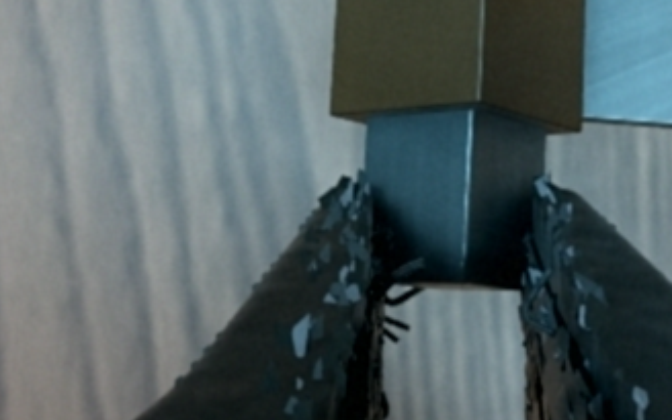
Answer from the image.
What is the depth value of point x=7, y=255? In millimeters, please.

186

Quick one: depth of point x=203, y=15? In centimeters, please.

18.8

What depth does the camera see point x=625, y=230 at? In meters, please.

0.185

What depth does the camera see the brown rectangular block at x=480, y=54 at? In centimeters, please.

8.8

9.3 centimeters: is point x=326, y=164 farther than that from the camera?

yes

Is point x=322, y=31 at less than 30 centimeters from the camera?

yes

